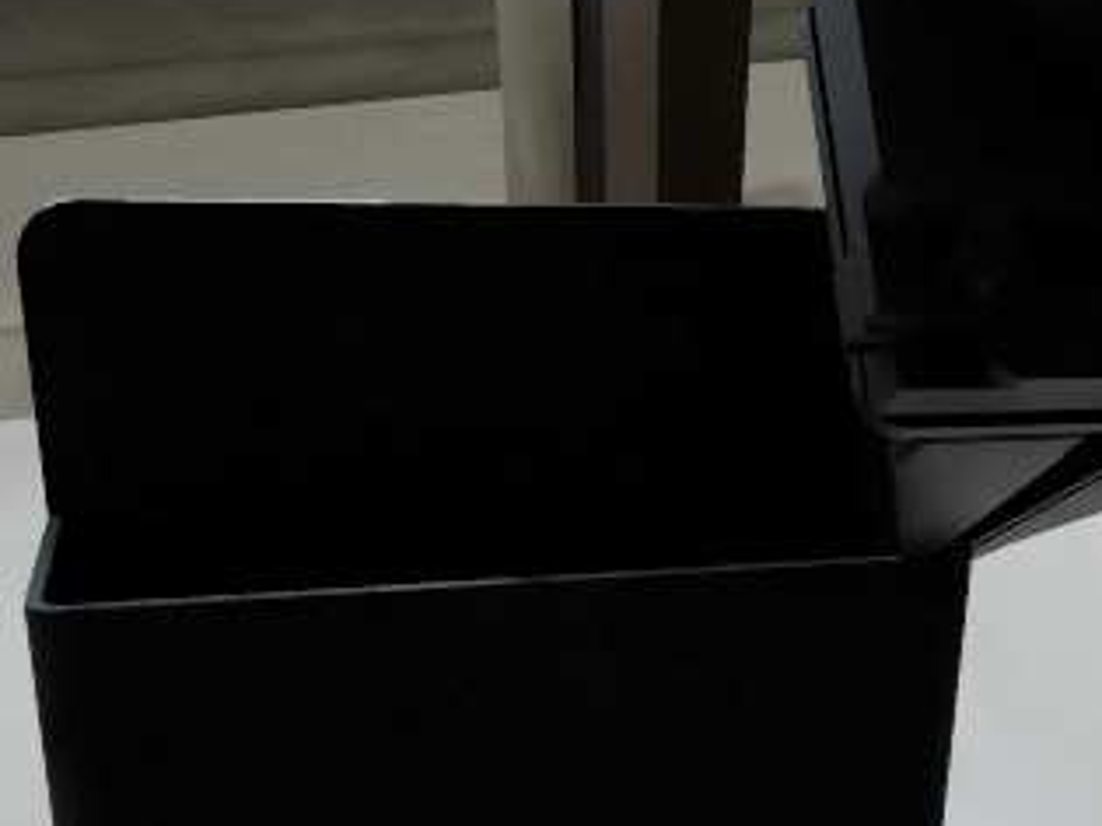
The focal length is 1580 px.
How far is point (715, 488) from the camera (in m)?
0.246
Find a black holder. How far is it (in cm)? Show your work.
Pixel: (386, 614)
Opposite edges: (31, 673), (961, 654)
Size in pixels = sqrt((961 - 31)^2 + (673 - 654)^2) = 930 px
Actual size: about 12.2 cm
Depth = focal length * actual size / size in pixels = 1580 * 12.2 / 930 = 20.7 cm
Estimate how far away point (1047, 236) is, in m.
0.161
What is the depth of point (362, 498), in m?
0.230
